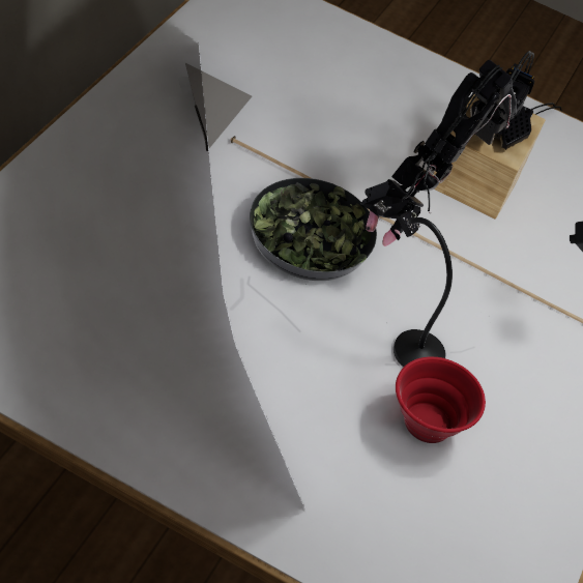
Based on this photo, what's the distance between the surface at (423, 576) and the green leaves at (279, 202)?
My estimate is 0.71 m.

What distance separates the red ribbed cup at (447, 389) from the camera?
Roughly 1.77 m from the viewpoint.

Compute the depth of the green leaves at (279, 202) in camera coordinates.
2.01 m from the camera.

the depth at the surface at (551, 129)?
Estimated at 2.30 m.

Please identify which of the surface at (300, 151) and the surface at (128, 342) is nearest the camera.
Should be the surface at (128, 342).

From where this photo was taken, how far away is the surface at (354, 513)?
Approximately 1.65 m.

What's the depth of the surface at (423, 576) in this frame?
Around 1.60 m.

Please report the distance between the lens and the surface at (570, 492).
That's 1.74 m.

